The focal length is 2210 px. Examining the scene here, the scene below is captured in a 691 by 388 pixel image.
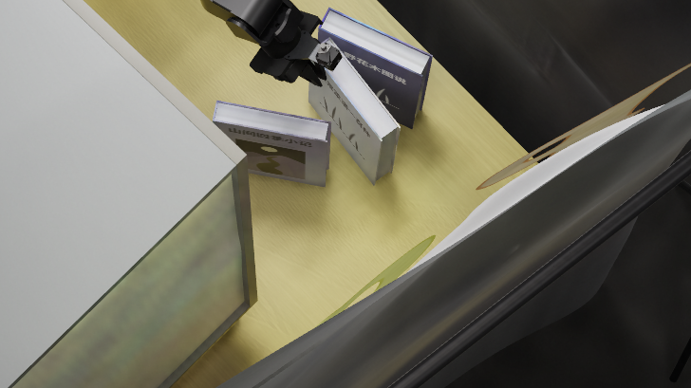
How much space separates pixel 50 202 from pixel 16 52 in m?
0.174

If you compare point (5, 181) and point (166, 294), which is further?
point (166, 294)

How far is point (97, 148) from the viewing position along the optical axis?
2.393m

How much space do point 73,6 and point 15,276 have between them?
30.8cm

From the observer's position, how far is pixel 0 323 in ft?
7.696

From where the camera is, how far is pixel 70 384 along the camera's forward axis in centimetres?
262.7

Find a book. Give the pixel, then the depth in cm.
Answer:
[283,135], 312.6 cm

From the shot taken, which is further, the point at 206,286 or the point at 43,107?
the point at 206,286

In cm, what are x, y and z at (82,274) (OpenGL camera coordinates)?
(-28.1, -8.6, -235.9)

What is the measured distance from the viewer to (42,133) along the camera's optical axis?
2.396m

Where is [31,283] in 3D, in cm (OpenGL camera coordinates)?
(-33.4, -9.5, -235.6)

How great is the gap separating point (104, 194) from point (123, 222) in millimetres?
38

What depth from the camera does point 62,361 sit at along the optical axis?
249.9 cm

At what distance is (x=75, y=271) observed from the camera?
2360mm

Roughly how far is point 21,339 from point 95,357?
0.938 ft

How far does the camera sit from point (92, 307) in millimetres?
2361

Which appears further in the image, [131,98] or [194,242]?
[194,242]

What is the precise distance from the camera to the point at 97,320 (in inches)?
97.64
